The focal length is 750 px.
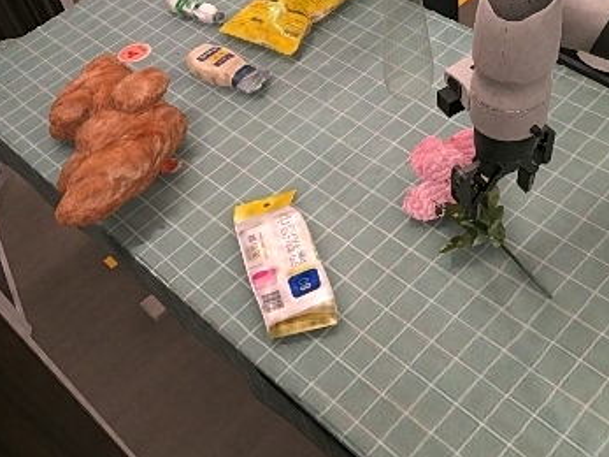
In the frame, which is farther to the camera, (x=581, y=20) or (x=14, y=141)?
(x=14, y=141)

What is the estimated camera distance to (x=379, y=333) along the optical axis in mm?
1004

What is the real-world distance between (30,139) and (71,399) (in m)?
0.582

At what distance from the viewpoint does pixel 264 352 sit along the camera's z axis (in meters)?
1.014

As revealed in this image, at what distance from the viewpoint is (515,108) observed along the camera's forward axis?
790mm

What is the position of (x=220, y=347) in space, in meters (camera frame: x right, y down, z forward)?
(-0.127, 0.179, 1.135)

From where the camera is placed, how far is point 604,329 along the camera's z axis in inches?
37.58

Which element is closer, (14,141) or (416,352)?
(416,352)

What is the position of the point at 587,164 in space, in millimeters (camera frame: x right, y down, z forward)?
(428, -97, 1126)

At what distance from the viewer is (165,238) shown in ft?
3.834

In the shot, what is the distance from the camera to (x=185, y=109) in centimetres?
135.0

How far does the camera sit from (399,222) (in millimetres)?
1115

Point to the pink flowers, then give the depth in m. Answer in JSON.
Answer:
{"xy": [432, 157], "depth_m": 1.044}

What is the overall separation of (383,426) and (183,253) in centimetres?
41.3

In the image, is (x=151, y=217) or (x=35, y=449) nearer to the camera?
(x=35, y=449)

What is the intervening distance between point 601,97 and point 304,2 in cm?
56.9

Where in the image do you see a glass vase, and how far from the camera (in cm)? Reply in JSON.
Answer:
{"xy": [413, 60], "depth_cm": 120.0}

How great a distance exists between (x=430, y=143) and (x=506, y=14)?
37.9 cm

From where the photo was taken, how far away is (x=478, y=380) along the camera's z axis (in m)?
0.939

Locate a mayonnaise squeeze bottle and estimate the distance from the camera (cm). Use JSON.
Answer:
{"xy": [223, 62], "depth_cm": 134.9}
